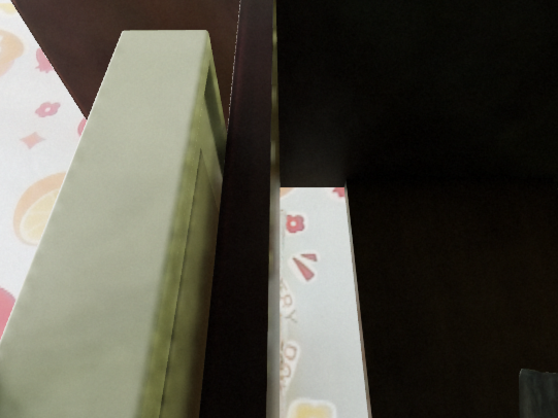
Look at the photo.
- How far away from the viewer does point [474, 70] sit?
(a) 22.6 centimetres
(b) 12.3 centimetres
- a
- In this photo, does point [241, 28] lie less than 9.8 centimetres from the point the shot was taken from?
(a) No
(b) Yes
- a
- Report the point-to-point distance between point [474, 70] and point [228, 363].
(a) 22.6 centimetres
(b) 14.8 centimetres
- a
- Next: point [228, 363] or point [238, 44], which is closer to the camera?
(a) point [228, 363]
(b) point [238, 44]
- a
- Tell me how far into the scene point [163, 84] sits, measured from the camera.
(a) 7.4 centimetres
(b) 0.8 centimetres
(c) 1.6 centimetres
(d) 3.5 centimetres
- a
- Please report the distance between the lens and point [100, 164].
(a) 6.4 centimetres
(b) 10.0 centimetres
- a
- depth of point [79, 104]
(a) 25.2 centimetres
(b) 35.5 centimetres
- a
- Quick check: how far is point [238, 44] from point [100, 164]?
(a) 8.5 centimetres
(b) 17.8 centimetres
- a
